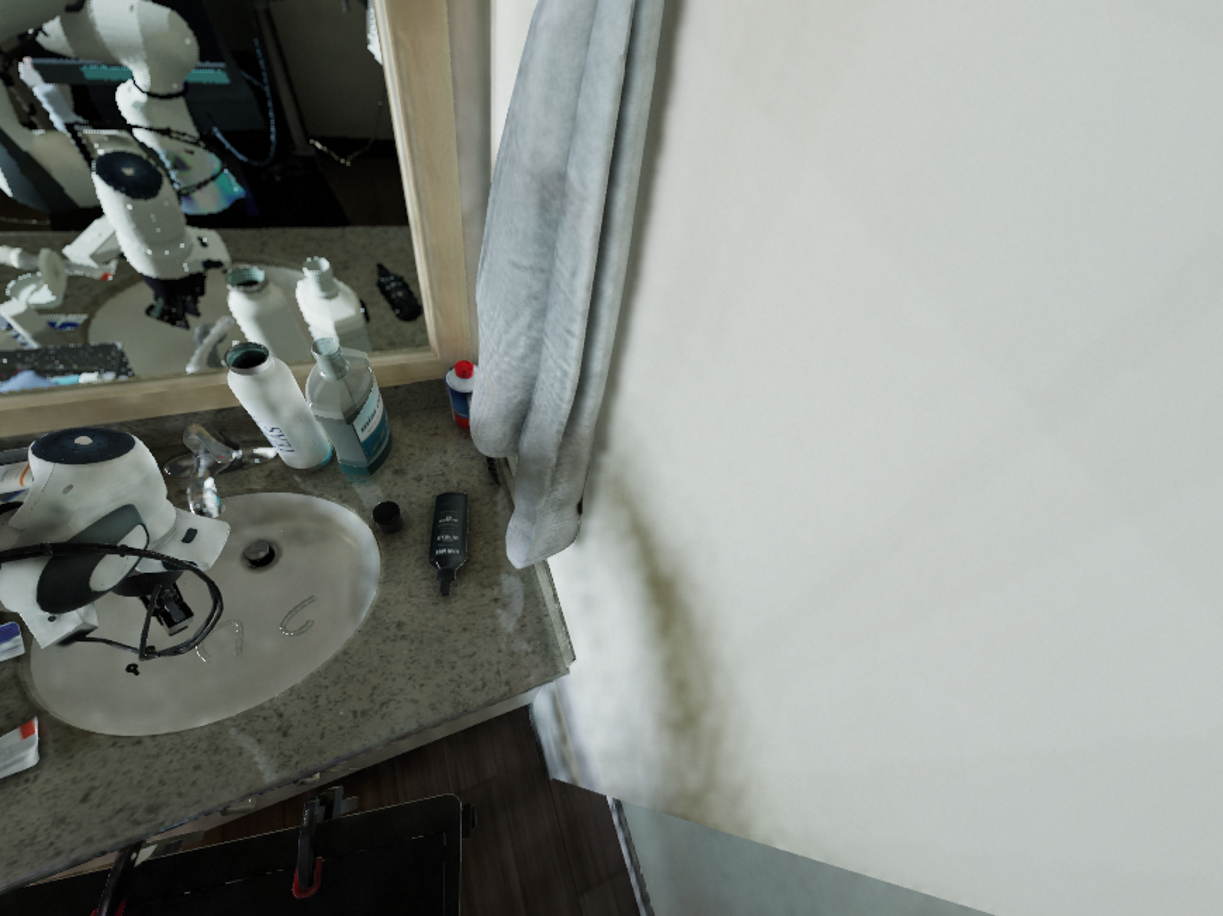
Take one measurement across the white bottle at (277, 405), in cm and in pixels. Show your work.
Actual size ≈ 7.6 cm
Edges: (254, 421), (299, 391)
Size in the image = √((299 - 254)² + (421 - 391)²) = 54 px
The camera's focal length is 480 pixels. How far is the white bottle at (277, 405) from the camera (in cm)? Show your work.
Distance from the camera = focal length · actual size / size in the image = 480 · 7.6 / 54 = 67.6 cm
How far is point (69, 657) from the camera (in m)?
0.669
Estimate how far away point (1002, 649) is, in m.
0.135
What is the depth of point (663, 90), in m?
0.237
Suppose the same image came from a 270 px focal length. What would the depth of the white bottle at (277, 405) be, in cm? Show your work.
Distance from the camera = focal length · actual size / size in the image = 270 · 7.6 / 54 = 38.0 cm
